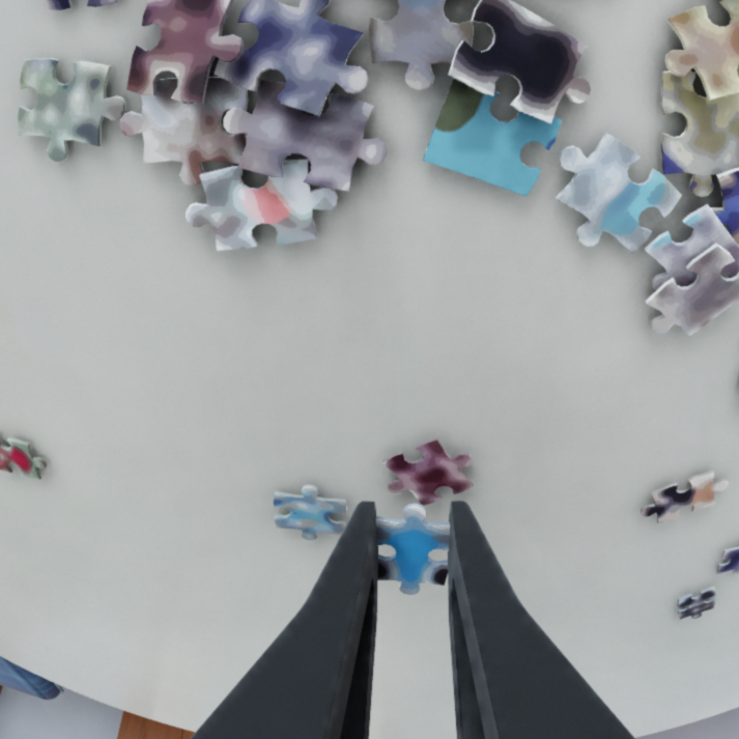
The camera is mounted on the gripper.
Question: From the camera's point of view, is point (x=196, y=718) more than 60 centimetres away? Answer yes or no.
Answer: no

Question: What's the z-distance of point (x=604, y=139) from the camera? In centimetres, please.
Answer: 8.4

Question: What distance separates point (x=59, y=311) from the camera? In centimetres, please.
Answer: 11.4

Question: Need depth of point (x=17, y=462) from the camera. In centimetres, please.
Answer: 14.4

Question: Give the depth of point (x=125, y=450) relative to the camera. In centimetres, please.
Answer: 14.1

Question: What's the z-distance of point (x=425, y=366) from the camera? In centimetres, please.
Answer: 11.8

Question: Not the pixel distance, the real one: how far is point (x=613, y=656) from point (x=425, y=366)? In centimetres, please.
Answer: 18.6

